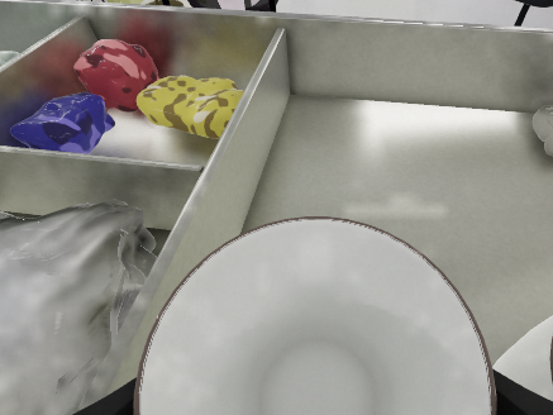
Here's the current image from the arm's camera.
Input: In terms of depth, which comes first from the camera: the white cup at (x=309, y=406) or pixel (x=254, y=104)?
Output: white cup at (x=309, y=406)
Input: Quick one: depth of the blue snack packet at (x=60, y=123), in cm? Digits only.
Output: 27.3
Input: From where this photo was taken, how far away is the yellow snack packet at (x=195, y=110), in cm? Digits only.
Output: 28.7
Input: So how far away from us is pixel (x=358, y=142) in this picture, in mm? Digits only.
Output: 282
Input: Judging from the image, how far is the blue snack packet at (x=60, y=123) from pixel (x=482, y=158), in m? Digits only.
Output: 0.344
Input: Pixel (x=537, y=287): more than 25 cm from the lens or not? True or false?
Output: false
